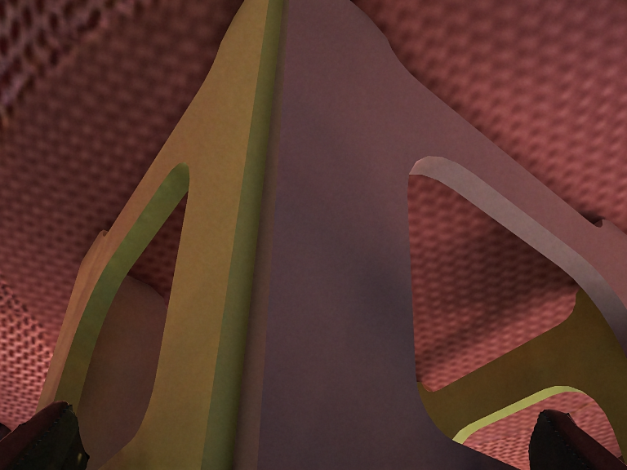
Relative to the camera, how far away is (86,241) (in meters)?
0.269

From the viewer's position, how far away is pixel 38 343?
335 mm

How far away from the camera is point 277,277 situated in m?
0.087

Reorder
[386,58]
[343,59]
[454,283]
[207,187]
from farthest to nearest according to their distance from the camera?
[454,283] → [386,58] → [343,59] → [207,187]

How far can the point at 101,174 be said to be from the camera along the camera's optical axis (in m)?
0.238

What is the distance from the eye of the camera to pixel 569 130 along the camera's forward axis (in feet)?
0.711

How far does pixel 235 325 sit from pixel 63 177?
0.196 meters

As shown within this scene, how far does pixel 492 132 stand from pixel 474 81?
28mm

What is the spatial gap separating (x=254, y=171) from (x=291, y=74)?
0.114 feet

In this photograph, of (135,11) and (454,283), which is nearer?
(135,11)

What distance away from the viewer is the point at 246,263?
0.093 metres

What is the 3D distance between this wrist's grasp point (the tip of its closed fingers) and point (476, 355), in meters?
0.265

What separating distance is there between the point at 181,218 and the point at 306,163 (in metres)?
0.161

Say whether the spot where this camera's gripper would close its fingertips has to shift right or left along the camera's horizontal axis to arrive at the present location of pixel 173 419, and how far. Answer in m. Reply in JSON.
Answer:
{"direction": "left", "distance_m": 0.023}

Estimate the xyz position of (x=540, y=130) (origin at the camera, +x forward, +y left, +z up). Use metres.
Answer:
(0.217, -0.102, 0.047)

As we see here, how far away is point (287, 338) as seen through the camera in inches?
3.20

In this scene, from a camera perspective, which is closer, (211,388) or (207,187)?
(211,388)

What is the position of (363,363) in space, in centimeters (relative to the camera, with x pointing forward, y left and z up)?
(8.9, -0.9, -2.4)

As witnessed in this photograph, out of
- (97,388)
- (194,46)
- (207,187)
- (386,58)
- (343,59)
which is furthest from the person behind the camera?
(97,388)

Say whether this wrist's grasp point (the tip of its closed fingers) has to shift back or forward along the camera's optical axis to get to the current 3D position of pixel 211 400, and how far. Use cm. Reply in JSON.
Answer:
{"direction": "back", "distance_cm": 2.3}

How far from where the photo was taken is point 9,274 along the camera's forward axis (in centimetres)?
28.8

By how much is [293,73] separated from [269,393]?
0.085m

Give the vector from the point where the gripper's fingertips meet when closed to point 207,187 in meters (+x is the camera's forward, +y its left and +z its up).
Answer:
(0.024, 0.025, 0.051)

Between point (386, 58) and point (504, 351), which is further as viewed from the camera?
point (504, 351)

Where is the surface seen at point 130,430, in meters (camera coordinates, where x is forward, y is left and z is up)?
(0.222, 0.084, -0.090)

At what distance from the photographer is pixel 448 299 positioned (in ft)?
0.967

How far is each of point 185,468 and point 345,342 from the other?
0.111 ft
